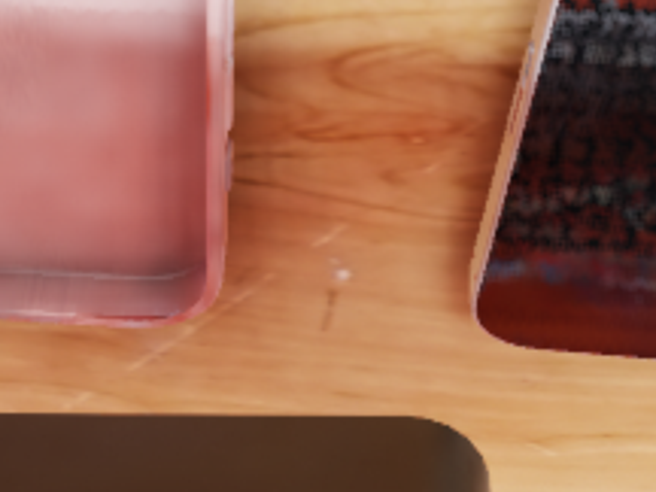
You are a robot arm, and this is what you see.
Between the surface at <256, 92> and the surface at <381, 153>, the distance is 2 cm.
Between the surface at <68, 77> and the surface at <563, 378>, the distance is 10 cm.
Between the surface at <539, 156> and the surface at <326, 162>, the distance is 3 cm.
